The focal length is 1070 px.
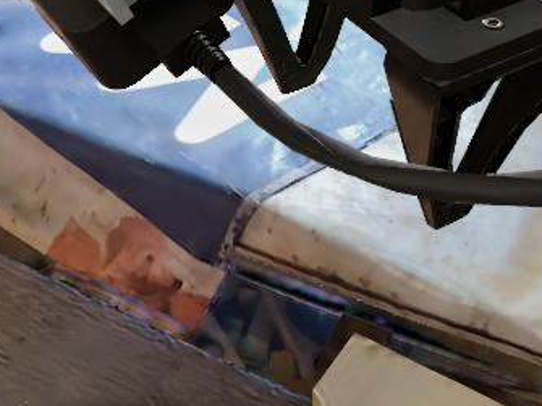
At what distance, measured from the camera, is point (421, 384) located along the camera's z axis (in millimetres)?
328

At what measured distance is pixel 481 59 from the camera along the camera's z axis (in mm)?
249

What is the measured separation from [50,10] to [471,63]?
10.0cm

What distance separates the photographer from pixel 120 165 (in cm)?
110.1

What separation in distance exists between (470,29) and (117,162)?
87.3 centimetres

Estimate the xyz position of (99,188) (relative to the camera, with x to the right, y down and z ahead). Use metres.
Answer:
(-0.177, -0.015, 1.116)

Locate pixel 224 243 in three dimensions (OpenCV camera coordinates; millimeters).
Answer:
(-46, 39, 1056)

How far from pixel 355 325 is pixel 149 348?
2.706 feet

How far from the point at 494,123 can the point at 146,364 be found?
14.6cm

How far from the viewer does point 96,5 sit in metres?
0.250

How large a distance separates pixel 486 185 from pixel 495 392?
3.126 ft

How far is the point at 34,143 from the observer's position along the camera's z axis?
1125 mm

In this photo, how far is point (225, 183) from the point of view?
3.426 feet

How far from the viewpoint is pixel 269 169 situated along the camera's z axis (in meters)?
1.054

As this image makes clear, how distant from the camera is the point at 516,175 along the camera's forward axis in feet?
0.597

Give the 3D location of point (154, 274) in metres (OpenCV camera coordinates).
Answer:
(-0.120, 0.073, 1.120)

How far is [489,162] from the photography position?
1.014 ft
